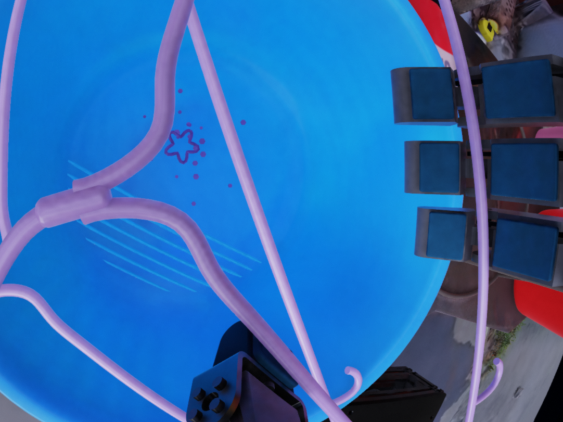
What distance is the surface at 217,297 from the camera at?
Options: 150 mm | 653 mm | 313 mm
313 mm
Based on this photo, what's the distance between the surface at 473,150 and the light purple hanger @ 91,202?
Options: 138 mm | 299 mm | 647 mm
138 mm
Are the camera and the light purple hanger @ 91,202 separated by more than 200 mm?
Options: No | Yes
No
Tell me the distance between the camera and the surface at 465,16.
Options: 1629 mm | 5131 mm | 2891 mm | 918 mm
918 mm
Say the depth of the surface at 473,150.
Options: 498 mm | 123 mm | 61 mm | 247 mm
123 mm
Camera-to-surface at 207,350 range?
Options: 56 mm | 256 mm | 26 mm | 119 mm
256 mm
